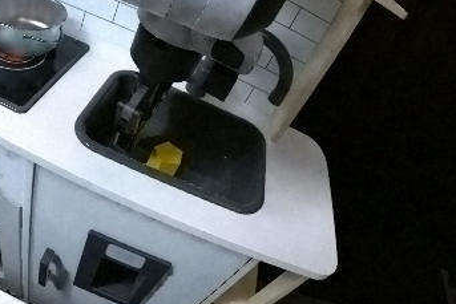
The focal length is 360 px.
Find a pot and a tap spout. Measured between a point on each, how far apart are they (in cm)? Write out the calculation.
Pot: at (39, 20), depth ~ 51.4 cm
Tap spout: at (285, 59), depth ~ 44.7 cm
Gap in the image plane ~ 36.5 cm
Depth gap = 51.4 - 44.7 = 6.7 cm
Distance = sqrt(gap in the image plane**2 + depth gap**2) = sqrt(36.5**2 + 6.7**2) = 37.1 cm
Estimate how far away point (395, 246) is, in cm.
130.2
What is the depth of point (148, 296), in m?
0.499
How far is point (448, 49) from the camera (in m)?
1.074
